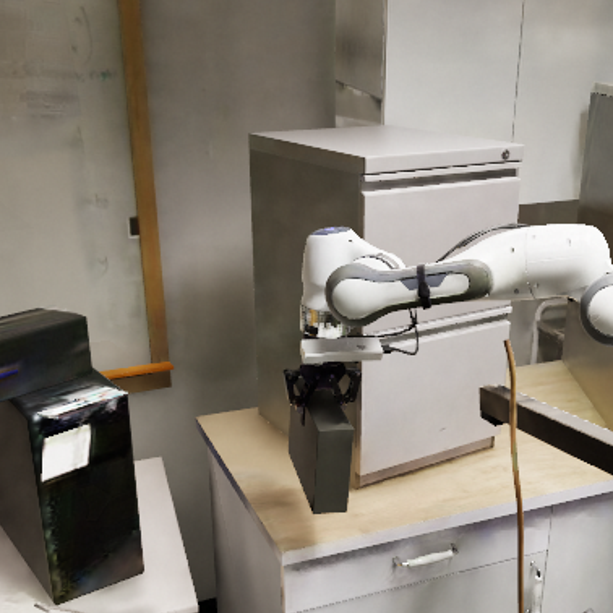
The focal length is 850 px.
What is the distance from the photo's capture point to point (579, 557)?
1.82m

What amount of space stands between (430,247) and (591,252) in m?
0.46

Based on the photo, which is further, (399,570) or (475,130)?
(475,130)

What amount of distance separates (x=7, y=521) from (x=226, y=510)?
1.644 ft

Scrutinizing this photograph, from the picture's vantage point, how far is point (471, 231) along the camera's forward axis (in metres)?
1.68

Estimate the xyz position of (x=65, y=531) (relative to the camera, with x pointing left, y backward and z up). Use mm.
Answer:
(487, -1701, -455)

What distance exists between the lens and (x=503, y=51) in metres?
2.16

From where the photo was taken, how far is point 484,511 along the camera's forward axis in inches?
65.38

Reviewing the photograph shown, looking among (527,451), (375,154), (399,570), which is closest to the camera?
(375,154)

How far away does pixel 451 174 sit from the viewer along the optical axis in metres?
1.64

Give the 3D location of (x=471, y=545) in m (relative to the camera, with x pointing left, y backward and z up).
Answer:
(-0.340, -1.701, -0.494)

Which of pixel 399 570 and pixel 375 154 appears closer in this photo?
pixel 375 154

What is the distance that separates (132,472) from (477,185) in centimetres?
91.2

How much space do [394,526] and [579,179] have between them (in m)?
1.23

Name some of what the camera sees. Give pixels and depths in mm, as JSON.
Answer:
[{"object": "computer", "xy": [62, 539], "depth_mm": 1701}]

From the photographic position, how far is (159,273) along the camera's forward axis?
7.469 feet

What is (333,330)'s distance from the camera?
1.43 m

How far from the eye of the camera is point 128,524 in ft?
5.85
